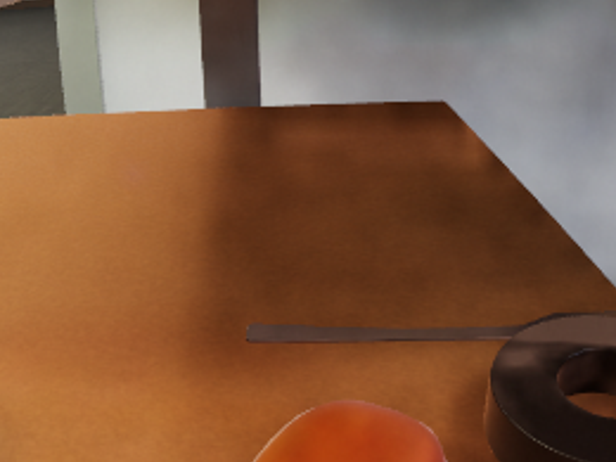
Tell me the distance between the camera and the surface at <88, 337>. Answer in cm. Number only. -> 25.1
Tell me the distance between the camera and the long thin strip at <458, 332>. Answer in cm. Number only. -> 24.7
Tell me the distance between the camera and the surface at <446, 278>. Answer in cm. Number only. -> 28.7
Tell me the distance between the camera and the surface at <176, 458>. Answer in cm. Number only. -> 19.4
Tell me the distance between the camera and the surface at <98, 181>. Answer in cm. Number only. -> 40.0
